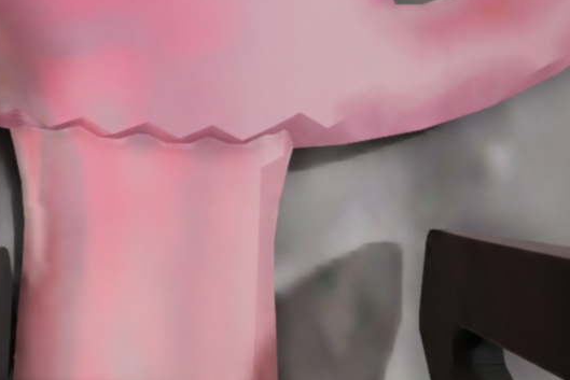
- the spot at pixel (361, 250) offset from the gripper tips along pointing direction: 11 millimetres
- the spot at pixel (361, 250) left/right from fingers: 21 millimetres right
